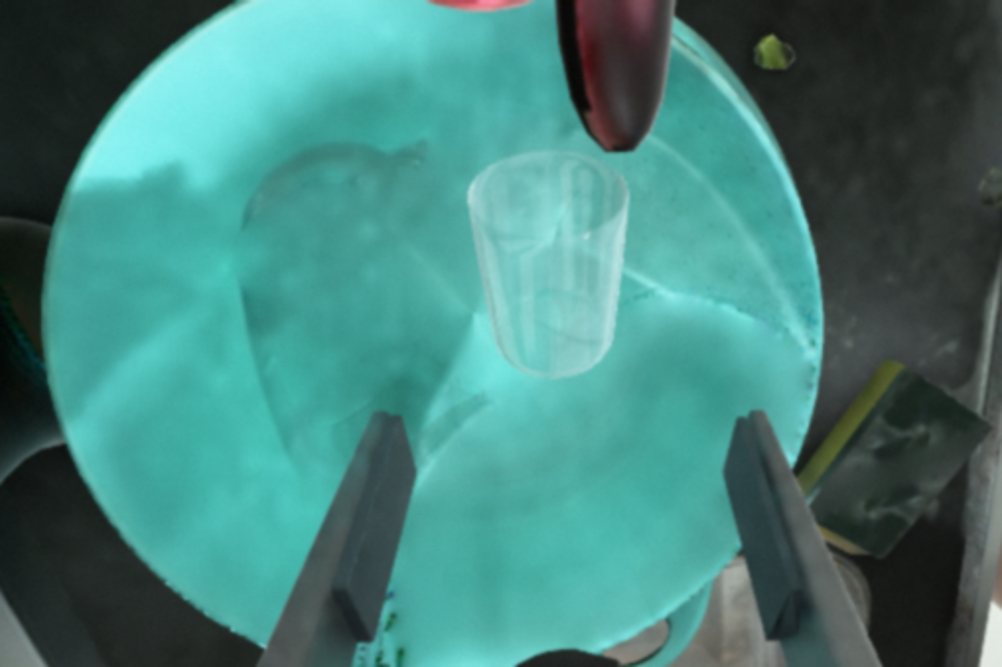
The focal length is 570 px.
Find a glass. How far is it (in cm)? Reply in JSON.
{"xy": [567, 247], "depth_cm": 18.0}
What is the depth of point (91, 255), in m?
0.146
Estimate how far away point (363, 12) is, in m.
0.145
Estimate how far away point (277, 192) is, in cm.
19.5
